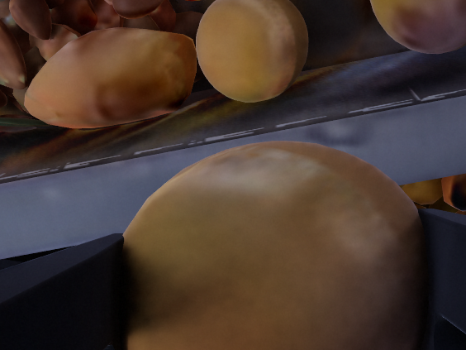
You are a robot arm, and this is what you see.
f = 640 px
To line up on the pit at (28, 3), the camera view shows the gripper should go up.
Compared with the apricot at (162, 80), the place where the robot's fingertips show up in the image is lower.
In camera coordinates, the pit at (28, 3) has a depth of 20 centimetres.
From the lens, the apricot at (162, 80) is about 20 centimetres away.
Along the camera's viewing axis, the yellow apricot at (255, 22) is 19 centimetres out.
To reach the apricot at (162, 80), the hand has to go left.
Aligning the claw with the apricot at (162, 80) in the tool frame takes 3 centimetres left and 1 centimetre down.
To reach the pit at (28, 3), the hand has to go left.
